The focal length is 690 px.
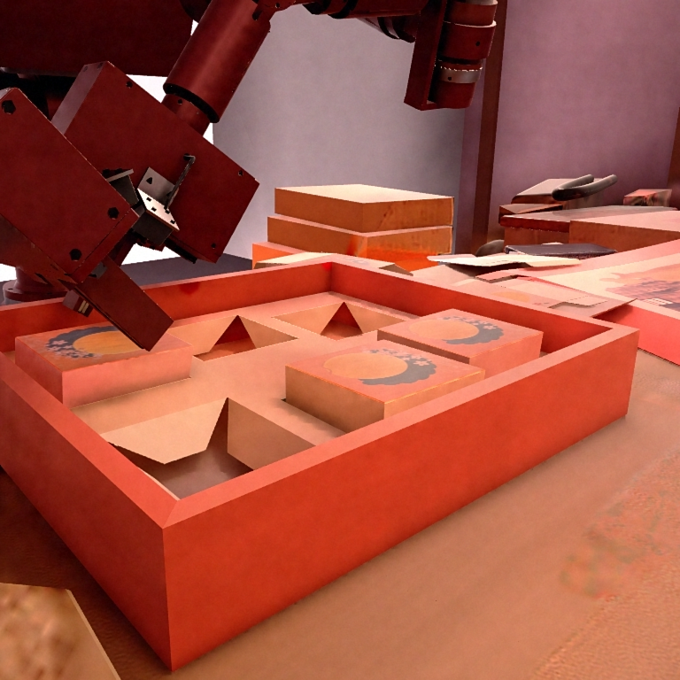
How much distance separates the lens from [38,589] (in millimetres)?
131

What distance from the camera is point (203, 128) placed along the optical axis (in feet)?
1.660

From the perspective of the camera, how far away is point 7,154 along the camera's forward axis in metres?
0.278

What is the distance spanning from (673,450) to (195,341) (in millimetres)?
365

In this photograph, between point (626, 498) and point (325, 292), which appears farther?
point (325, 292)

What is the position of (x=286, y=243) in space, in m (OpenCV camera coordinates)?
(-0.148, -0.268, 1.903)

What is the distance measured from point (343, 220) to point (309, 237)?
11.4 centimetres

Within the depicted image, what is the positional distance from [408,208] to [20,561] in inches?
61.18

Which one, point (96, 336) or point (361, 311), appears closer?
point (96, 336)

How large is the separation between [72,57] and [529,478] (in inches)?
26.24

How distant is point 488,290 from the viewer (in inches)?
30.95

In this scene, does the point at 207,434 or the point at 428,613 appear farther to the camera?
the point at 207,434

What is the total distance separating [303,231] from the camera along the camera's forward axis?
1.835 meters

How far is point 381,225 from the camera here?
1.731 m

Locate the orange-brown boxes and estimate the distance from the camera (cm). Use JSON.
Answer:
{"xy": [335, 208], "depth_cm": 177.7}

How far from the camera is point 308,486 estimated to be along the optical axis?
279 millimetres

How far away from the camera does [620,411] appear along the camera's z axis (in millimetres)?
478

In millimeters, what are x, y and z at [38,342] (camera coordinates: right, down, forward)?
(-192, 1, 439)
